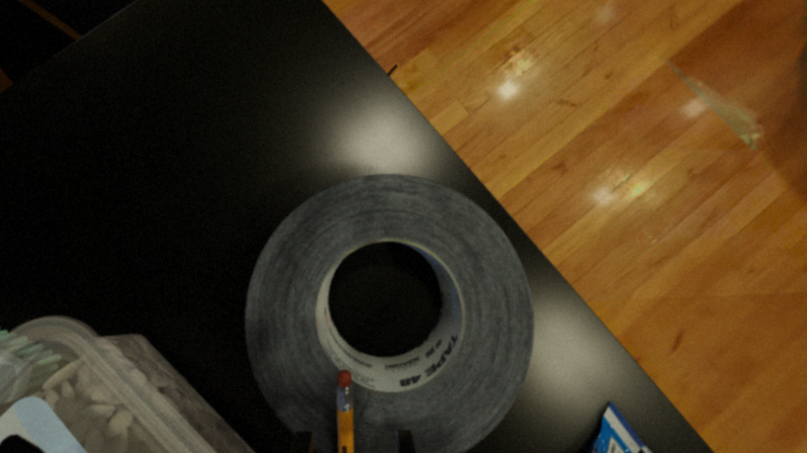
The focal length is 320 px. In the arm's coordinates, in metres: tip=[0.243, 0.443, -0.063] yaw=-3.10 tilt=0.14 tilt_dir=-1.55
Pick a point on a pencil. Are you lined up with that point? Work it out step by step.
Pencil: at (347, 425)
Where the gripper would land: (356, 411)
Gap right in the picture ≈ -0.004 m
Gap up in the picture ≈ 0.001 m
Picture right, in the arm's axes = (cos(yaw), sin(yaw)) = (cos(-3.10), sin(-3.10)) = (-0.999, -0.042)
Picture up, in the arm's axes = (-sin(yaw), cos(yaw)) = (0.042, -0.999)
Move = gap right · picture right + gap up · picture up = -0.004 · (-0.999, -0.042) + 0.001 · (0.042, -0.999) = (0.004, -0.001) m
New position = tip + move = (0.243, 0.443) + (0.004, -0.001) = (0.247, 0.442) m
Distance to move = √(0.004² + (-0.001)²) = 0.004 m
Lined up (within 0.02 m)? 0.004 < 0.02, so yes
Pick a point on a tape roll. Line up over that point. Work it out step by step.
Tape roll: at (468, 248)
Where the gripper would land: (356, 411)
Gap right in the picture ≈ 0.062 m
Gap up in the picture ≈ 0.084 m
Picture right, in the arm's axes = (cos(yaw), sin(yaw)) = (cos(-3.10), sin(-3.10)) = (-0.999, -0.042)
Picture up, in the arm's axes = (-sin(yaw), cos(yaw)) = (0.042, -0.999)
Move = gap right · picture right + gap up · picture up = 0.062 · (-0.999, -0.042) + 0.084 · (0.042, -0.999) = (-0.058, -0.087) m
New position = tip + move = (0.243, 0.443) + (-0.058, -0.087) = (0.185, 0.356) m
Distance to move = √((-0.058)² + (-0.087)²) = 0.105 m
Already lined up (within 0.02 m)? 0.105 ≥ 0.02, so no
